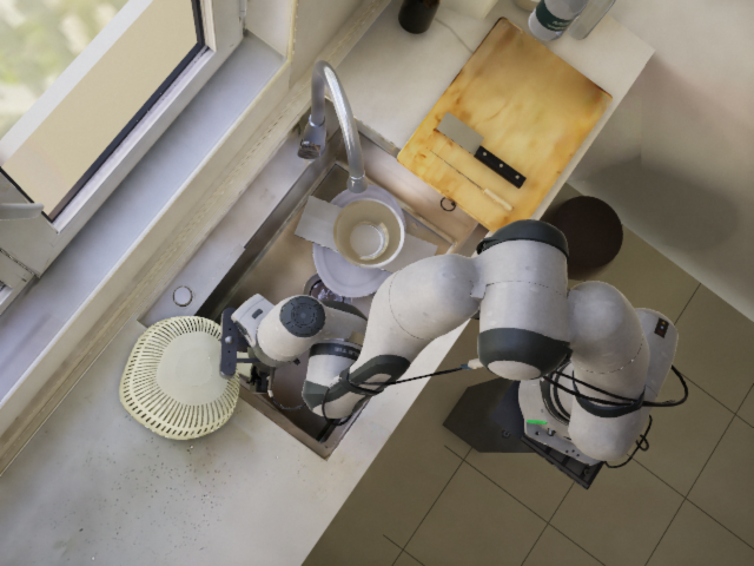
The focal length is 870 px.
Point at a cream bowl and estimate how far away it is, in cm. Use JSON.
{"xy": [370, 229], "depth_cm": 191.8}
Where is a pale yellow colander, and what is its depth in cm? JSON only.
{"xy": [198, 363], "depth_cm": 154.3}
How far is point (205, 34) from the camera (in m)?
1.453
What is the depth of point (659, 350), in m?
1.337
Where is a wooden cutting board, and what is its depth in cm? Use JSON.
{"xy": [508, 99], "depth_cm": 181.5}
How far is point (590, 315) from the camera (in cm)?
112.0
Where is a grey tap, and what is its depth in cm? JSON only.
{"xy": [318, 139], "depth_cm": 168.3}
